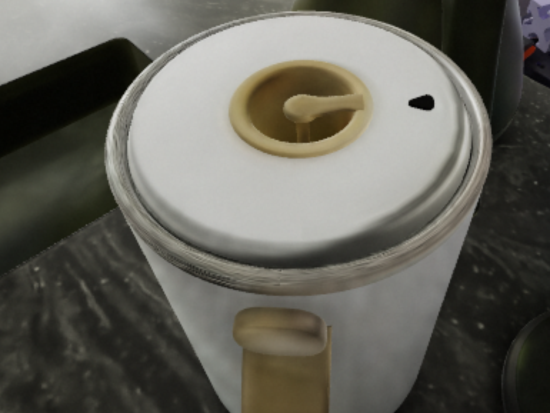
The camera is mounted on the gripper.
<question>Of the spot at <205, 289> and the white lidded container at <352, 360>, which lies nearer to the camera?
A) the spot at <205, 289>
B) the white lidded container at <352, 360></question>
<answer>A</answer>
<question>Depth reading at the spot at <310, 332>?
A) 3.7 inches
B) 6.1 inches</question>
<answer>A</answer>
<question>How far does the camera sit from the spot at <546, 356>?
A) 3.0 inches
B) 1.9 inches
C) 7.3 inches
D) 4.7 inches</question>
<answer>C</answer>
